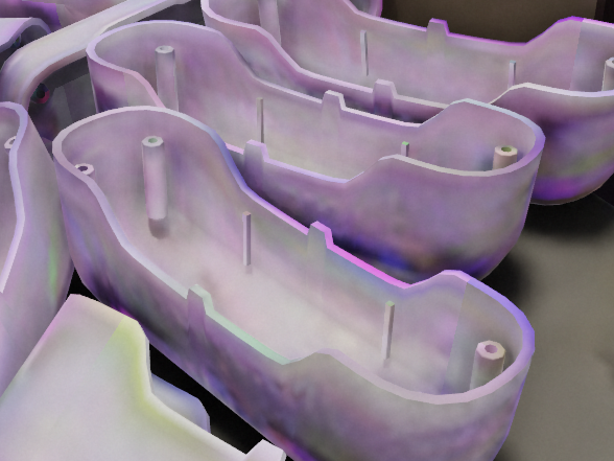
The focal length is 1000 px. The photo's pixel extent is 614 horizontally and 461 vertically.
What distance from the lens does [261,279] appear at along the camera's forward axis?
7.14 inches

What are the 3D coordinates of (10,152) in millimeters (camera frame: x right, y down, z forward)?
(-50, -13, 170)

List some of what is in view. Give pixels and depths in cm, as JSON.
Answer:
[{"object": "shell", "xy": [307, 342], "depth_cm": 17.3}]

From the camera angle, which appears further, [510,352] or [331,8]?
[331,8]

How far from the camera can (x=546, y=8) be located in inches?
8.09

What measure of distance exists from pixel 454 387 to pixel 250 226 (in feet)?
0.156

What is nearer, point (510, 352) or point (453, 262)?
point (510, 352)

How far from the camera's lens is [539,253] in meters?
0.189

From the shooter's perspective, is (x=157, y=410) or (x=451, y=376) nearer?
(x=157, y=410)

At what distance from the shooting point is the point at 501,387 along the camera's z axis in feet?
0.412

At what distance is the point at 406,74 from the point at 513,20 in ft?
0.084

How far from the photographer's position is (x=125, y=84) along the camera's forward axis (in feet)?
0.614

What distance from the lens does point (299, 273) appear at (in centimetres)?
17.3

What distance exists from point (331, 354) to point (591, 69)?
0.096 m

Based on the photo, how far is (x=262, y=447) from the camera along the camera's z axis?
0.124m

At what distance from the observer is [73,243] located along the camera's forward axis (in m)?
0.174

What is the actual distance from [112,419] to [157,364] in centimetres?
4.5

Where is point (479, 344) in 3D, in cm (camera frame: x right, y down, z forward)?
(2.4, 1.6, 13.9)
